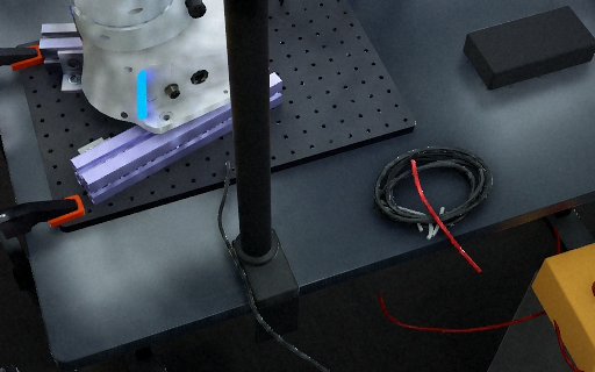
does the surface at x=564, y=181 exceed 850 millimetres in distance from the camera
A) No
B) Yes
B) Yes
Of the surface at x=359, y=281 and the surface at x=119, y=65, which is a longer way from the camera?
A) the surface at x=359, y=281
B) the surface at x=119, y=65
A) the surface at x=359, y=281
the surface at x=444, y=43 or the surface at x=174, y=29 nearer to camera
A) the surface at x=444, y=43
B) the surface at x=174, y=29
B) the surface at x=174, y=29
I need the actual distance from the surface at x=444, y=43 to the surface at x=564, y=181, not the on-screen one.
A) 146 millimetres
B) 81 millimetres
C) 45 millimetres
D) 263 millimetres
D) 263 millimetres
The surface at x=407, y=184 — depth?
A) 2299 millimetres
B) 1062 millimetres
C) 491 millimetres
B) 1062 millimetres
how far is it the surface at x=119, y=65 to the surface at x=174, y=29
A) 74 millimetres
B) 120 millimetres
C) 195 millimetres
A) 74 millimetres
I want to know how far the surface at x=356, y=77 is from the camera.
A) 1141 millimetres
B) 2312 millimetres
A) 1141 millimetres
